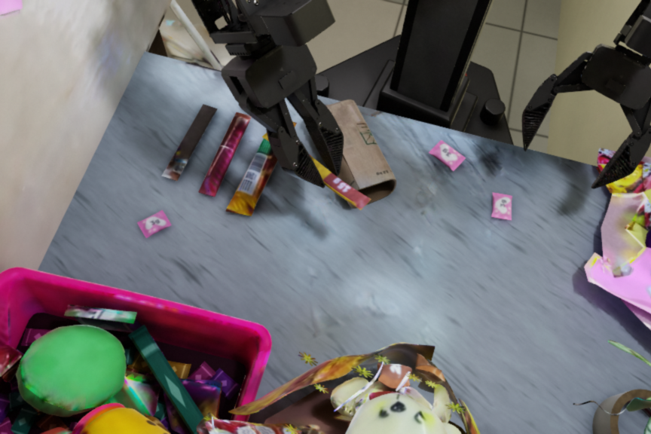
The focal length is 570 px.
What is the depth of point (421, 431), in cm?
44.9
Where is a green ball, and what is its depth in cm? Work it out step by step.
Position in the image: (99, 366)
Endpoints: (58, 327), (84, 412)
Apparent size = √((84 - 58)² + (412 - 327)²) = 89 px
Real size ≈ 9.5 cm
Depth = focal length × real size / apparent size = 570 × 9.5 / 89 = 60.8 cm
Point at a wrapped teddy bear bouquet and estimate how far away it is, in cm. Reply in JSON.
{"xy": [360, 397], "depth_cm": 50.8}
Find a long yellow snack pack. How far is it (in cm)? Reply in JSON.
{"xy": [335, 187], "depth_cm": 66.9}
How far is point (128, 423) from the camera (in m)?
0.556
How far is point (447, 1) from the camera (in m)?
1.031
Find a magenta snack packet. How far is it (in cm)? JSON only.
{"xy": [233, 128], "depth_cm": 80.4}
